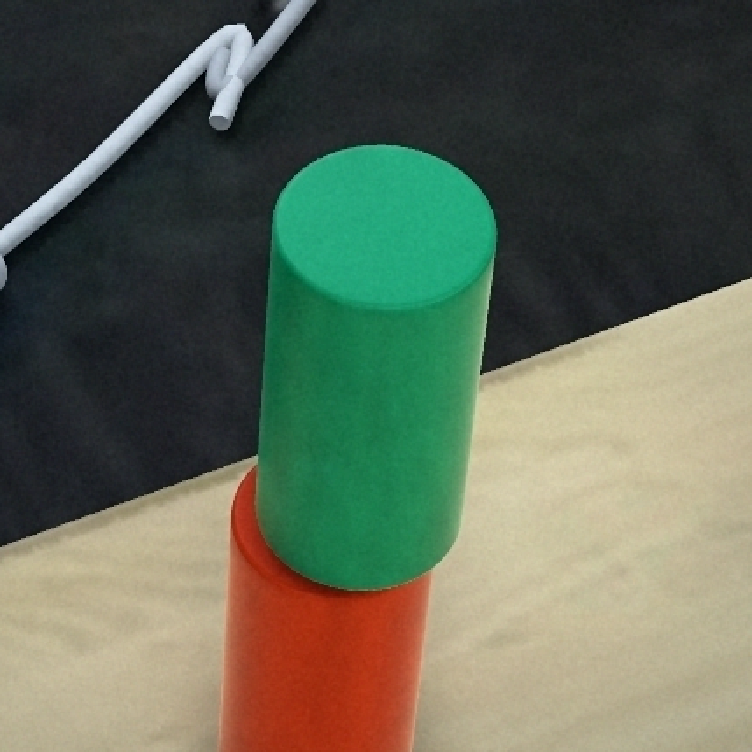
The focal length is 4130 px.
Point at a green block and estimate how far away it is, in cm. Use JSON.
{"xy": [367, 260], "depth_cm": 53.5}
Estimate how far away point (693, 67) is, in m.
1.962
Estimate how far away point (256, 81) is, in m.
1.940
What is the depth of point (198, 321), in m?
1.842
